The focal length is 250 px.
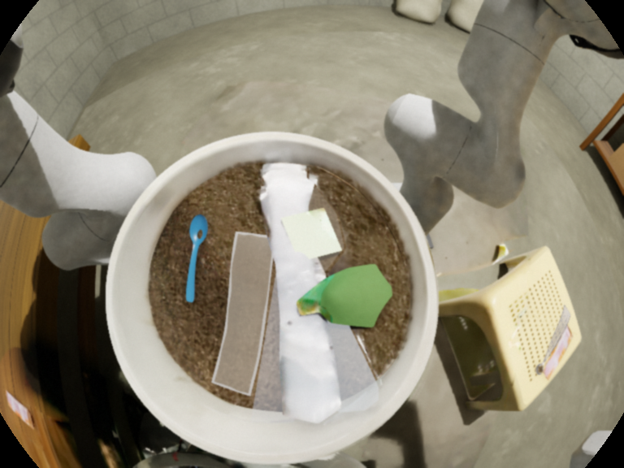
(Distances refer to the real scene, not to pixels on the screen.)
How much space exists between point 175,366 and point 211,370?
0.04 m

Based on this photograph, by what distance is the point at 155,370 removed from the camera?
0.18 m

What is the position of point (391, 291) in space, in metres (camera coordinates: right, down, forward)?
(0.073, 0.053, 0.217)

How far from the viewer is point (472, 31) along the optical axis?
19.3 centimetres

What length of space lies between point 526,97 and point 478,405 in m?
0.64

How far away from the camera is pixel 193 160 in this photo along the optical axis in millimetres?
235

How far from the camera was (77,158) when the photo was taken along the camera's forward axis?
205mm

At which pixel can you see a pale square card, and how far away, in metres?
(308, 227), 0.238 metres

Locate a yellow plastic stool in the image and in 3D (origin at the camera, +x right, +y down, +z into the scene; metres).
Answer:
[534,292], at (0.475, 0.124, 0.369)

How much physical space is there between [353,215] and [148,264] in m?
0.23

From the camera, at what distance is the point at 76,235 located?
0.25 m

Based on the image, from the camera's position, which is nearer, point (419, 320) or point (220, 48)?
point (419, 320)

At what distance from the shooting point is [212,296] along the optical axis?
238 millimetres

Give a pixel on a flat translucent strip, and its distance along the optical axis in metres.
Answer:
(249, 248), 0.238 metres

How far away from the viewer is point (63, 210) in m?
0.20

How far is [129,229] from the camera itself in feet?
0.68

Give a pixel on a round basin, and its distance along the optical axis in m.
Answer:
[223,421], 0.177 m

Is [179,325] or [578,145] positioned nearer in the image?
[179,325]

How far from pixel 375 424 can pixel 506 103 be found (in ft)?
1.22

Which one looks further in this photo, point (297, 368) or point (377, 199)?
point (377, 199)

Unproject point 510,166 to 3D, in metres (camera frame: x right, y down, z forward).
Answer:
(0.277, -0.095, 0.259)
